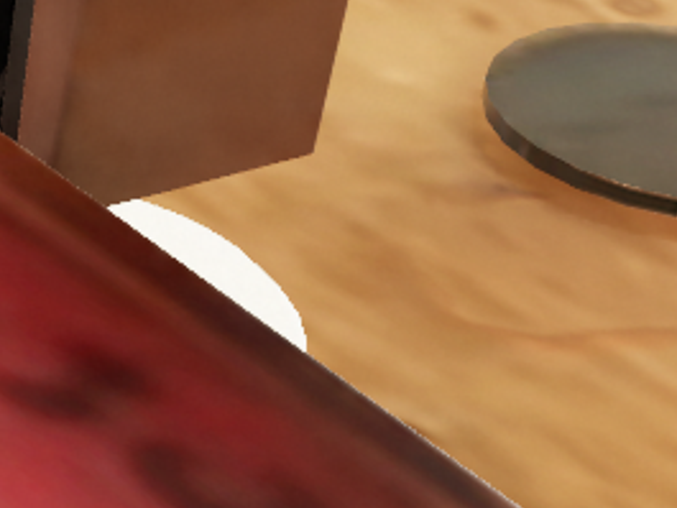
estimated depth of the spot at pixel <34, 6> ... 30cm
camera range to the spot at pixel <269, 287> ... 33cm
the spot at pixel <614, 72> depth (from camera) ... 38cm
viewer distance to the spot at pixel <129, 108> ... 31cm
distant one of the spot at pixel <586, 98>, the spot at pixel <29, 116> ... the spot at pixel <586, 98>
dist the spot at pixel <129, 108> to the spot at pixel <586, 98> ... 8cm
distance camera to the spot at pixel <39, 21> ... 30cm
